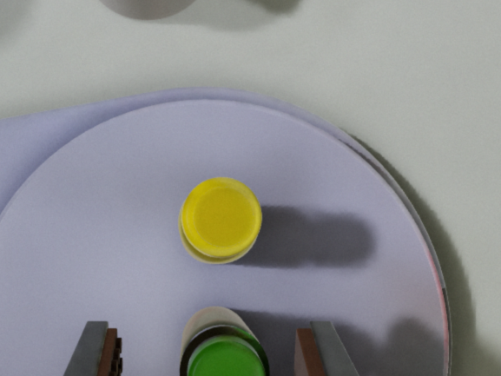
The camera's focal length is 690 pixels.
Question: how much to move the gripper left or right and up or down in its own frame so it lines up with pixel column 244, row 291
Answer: 1.2 centimeters right, 1.1 centimeters down

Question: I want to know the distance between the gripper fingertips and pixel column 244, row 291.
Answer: 5.7 centimeters

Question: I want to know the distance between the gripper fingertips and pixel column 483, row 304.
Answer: 13.6 centimeters

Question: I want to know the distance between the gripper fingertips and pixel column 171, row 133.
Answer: 8.2 centimeters

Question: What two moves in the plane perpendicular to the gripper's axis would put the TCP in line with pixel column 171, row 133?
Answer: 1.0 centimeters left, 3.2 centimeters up

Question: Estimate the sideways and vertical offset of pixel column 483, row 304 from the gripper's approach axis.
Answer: 9.8 centimeters right, 3.4 centimeters down

